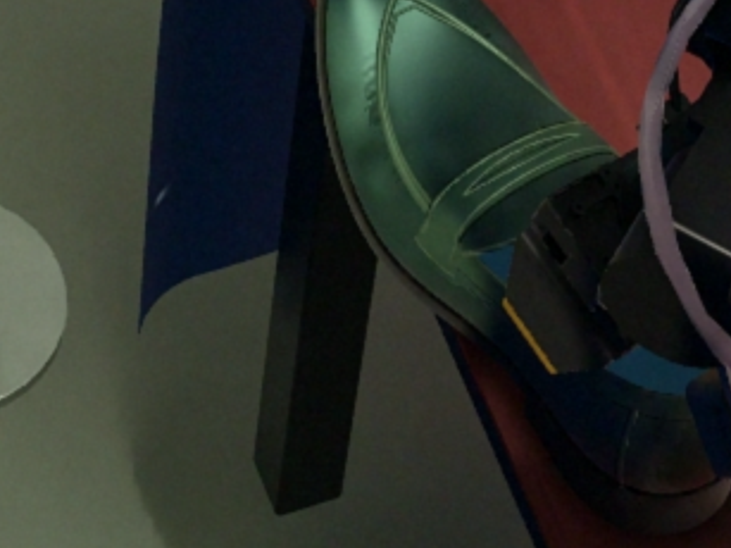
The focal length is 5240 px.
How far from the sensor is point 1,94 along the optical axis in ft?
10.002

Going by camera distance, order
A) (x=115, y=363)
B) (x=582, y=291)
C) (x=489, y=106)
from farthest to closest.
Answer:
(x=115, y=363) > (x=489, y=106) > (x=582, y=291)

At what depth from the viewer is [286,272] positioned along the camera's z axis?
2722 millimetres

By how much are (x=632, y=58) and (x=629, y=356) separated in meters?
0.164

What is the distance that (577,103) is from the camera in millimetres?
2216

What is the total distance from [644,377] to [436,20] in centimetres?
18.0

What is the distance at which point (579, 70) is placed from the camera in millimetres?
2224

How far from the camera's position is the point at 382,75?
2165mm

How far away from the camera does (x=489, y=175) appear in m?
2.119

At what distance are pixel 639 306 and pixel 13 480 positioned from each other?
1.107m

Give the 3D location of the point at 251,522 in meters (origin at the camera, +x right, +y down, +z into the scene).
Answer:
(-0.064, 0.139, 2.931)

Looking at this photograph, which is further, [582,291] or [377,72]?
[377,72]

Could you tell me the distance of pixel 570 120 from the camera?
2.148 metres

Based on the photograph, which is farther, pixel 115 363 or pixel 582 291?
pixel 115 363

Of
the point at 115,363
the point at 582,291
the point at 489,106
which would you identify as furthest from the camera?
the point at 115,363

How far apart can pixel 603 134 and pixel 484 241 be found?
0.133 metres

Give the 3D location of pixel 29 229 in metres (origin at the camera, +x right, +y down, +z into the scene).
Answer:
(-0.192, -0.025, 2.995)

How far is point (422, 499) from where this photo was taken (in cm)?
294.6

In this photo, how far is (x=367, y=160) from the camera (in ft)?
7.081

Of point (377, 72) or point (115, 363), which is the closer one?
point (377, 72)

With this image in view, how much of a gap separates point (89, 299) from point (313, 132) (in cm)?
44.6

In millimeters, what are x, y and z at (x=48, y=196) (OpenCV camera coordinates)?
(-182, -45, 3019)

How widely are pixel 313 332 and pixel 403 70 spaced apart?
584mm
